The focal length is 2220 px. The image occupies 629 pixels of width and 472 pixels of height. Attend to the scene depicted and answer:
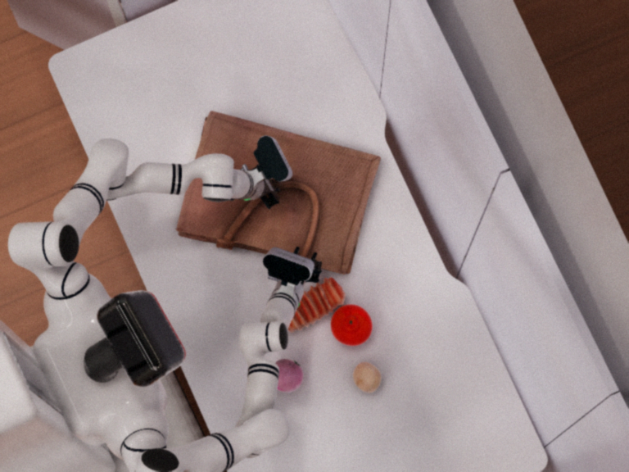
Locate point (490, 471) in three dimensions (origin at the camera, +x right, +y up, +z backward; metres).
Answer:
(0.356, -0.475, -4.472)

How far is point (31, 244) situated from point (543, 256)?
968 millimetres

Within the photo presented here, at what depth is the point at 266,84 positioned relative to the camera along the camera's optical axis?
4.61 metres

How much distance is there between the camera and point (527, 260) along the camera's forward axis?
3.68 meters

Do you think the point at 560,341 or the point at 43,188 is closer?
the point at 560,341

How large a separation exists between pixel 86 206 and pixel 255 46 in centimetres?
72.9

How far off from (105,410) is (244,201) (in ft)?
2.34

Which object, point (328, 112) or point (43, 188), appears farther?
point (43, 188)

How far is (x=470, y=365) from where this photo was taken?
14.794ft

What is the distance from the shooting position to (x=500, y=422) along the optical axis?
176.73 inches

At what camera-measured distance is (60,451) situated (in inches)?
160.74

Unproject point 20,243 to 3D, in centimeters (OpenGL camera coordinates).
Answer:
(-52.6, -1.4, -396.7)

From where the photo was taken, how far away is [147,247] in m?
4.56

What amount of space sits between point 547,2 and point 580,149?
7.579 feet

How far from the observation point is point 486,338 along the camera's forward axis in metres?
4.52

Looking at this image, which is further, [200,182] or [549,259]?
[200,182]

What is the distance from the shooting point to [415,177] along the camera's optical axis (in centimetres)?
458.7
